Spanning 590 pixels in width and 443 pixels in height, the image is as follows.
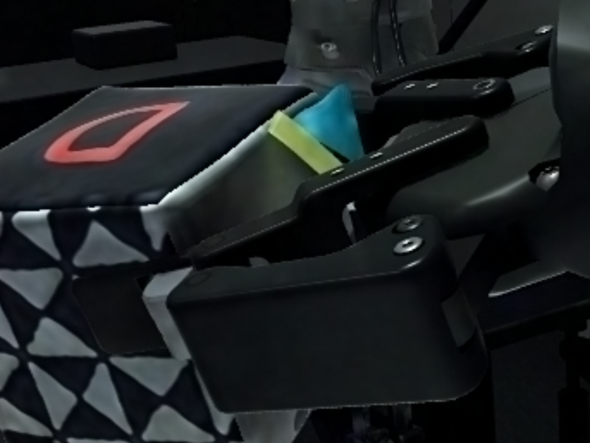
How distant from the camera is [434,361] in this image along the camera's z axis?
0.581 ft

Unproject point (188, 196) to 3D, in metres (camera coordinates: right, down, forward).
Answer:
(-0.024, -0.006, 0.232)

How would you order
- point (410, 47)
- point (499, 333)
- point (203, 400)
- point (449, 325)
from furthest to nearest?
point (410, 47) → point (499, 333) → point (203, 400) → point (449, 325)

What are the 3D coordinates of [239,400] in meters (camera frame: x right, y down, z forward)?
(-0.011, 0.035, 0.203)

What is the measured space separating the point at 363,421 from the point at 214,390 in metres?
0.43

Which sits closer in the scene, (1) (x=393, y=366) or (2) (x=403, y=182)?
(1) (x=393, y=366)

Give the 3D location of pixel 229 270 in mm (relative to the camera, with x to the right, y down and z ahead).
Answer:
(-13, 9, 203)

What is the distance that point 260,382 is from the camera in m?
0.20

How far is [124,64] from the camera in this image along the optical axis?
1.44 metres

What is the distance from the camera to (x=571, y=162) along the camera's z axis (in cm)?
18.8

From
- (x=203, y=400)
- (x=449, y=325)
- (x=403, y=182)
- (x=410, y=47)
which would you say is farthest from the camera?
(x=410, y=47)

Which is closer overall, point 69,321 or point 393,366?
point 393,366

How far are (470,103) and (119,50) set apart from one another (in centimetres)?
124.4

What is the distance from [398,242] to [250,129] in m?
0.09

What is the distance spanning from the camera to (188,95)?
28.9 centimetres

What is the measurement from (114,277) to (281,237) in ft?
0.15

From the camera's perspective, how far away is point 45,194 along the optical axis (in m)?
0.24

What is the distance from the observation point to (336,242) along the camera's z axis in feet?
0.72

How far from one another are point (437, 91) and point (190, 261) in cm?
7.3

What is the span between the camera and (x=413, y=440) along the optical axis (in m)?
0.64

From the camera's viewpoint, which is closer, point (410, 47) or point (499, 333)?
point (499, 333)

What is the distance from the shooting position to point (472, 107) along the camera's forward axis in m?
0.24
